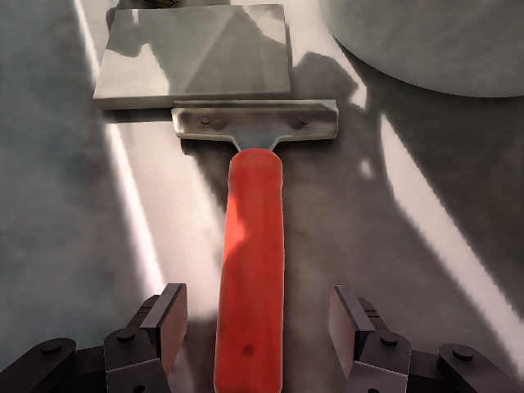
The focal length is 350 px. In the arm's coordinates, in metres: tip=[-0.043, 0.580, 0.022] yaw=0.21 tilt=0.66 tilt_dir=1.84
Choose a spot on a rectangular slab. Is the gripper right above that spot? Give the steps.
Rectangular slab: pixel (218, 45)
Going straight down, the gripper lands at: (259, 310)
Error right in the picture ≈ -0.032 m
Error up in the picture ≈ 0.181 m
Picture right, in the arm's axes = (cos(yaw), sin(yaw)) = (cos(0.21), sin(0.21)) = (0.978, 0.208)
Picture up, in the arm's axes = (-sin(yaw), cos(yaw)) = (-0.208, 0.978)
Move = error right × picture right + error up × picture up = -0.032 × (0.978, 0.208) + 0.181 × (-0.208, 0.978) = (-0.069, 0.170) m
New position = tip + move = (-0.043, 0.580) + (-0.069, 0.170) = (-0.112, 0.750) m
Distance to move = √((-0.069)² + 0.170²) = 0.183 m
Lined up (within 0.02 m)? 0.183 ≥ 0.02, so no
